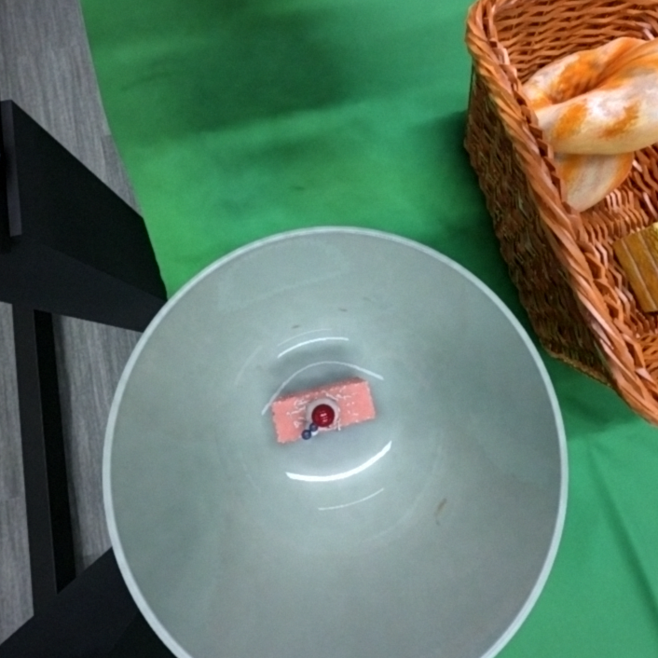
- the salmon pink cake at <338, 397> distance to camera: 18.1 centimeters.
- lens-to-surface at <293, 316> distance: 20.1 centimeters.
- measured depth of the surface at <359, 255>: 15.6 centimeters.
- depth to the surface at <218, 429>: 18.5 centimeters.
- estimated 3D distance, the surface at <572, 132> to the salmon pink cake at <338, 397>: 23.0 centimeters.
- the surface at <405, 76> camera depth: 27.8 centimeters.
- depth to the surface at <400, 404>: 21.2 centimeters.
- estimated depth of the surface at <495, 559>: 13.8 centimeters.
